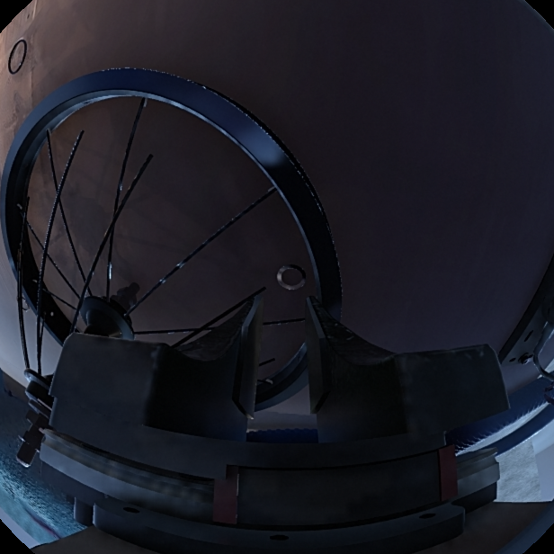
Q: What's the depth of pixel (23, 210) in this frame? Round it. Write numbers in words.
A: fourteen centimetres
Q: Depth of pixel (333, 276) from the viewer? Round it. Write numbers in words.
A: twelve centimetres
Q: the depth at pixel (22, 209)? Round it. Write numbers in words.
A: fourteen centimetres
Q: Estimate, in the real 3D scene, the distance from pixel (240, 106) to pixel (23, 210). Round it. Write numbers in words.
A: twenty-one centimetres
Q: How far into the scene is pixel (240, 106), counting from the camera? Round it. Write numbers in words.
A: ten centimetres
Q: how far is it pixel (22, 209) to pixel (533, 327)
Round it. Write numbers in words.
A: forty-seven centimetres
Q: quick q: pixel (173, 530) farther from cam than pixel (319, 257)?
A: no
